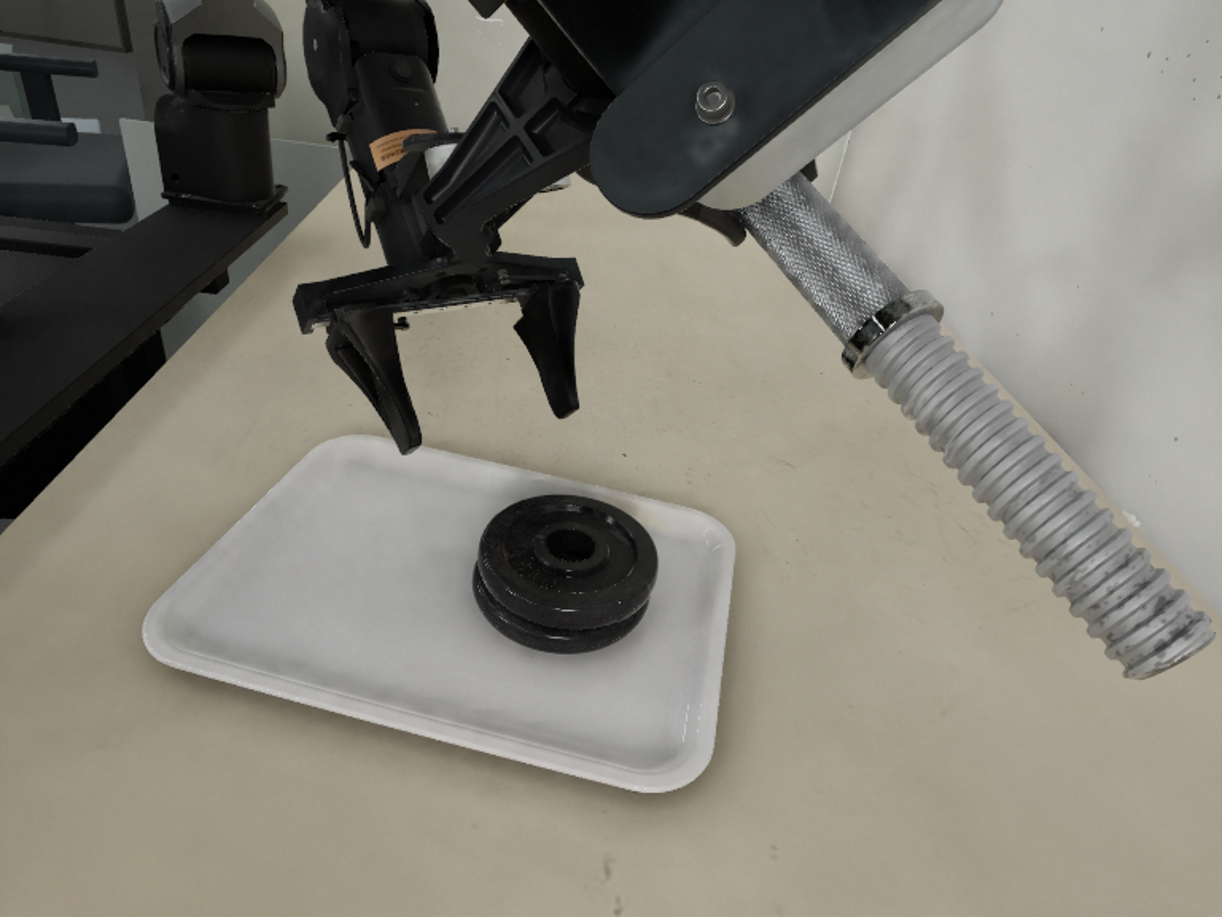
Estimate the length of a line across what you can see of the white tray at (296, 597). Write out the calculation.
Real size: about 26.4 cm
Edge pixels: (222, 536), (722, 665)
Apparent size = sqrt((722 - 222)^2 + (665 - 536)^2) = 516 px
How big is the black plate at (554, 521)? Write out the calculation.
Real size: about 9.2 cm
Edge pixels: (477, 561), (658, 561)
Apparent size = 658 - 477 = 181 px
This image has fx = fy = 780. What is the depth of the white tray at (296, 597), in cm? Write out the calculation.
Depth = focal length * real size / apparent size = 780 * 26.4 / 516 = 39.9 cm
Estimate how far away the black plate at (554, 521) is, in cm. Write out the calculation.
Depth = focal length * real size / apparent size = 780 * 9.2 / 181 = 39.6 cm
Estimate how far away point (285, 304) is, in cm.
67.8
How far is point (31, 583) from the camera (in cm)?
38.2
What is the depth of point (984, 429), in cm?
21.4
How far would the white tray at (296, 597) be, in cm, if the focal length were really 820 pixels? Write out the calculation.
Depth = focal length * real size / apparent size = 820 * 26.4 / 516 = 42.0 cm
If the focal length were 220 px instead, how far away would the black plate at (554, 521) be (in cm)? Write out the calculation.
Depth = focal length * real size / apparent size = 220 * 9.2 / 181 = 11.2 cm
